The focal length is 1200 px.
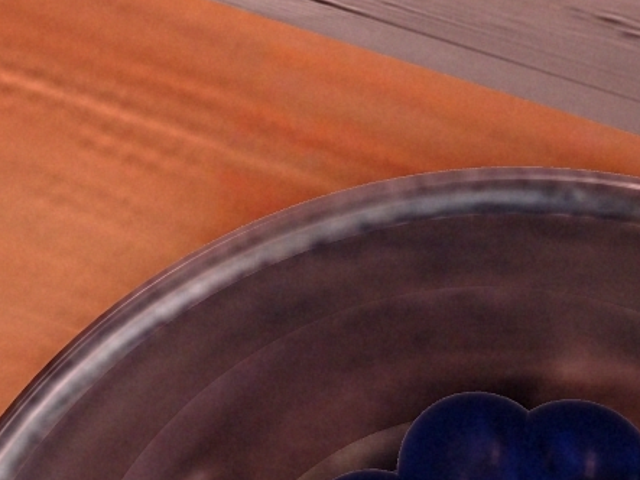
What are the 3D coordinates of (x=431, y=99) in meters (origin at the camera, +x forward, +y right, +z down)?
(0.158, 0.015, -0.019)

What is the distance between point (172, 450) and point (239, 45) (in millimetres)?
54

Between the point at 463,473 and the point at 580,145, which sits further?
the point at 580,145

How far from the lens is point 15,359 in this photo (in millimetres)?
157

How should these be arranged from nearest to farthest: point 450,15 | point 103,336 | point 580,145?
point 103,336 → point 450,15 → point 580,145

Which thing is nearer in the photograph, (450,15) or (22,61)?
(450,15)

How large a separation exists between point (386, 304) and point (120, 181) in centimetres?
4.2

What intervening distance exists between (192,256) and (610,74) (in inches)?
2.20

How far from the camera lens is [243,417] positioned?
0.486ft

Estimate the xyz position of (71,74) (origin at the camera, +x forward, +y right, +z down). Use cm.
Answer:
(16.2, -3.4, -2.2)

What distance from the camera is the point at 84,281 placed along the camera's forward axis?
158mm

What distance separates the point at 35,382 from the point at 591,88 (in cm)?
7.5

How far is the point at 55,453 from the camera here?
0.379 ft

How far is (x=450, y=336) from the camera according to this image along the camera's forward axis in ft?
0.487

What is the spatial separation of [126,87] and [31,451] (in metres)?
0.065

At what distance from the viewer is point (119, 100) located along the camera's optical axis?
0.527 ft

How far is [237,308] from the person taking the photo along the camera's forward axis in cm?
12.0

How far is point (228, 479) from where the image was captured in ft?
0.495

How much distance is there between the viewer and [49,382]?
10.8 centimetres

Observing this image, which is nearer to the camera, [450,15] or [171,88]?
[450,15]

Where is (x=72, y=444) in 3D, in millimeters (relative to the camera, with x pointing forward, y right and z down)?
(118, -24, 20)

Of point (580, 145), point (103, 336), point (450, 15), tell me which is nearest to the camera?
point (103, 336)
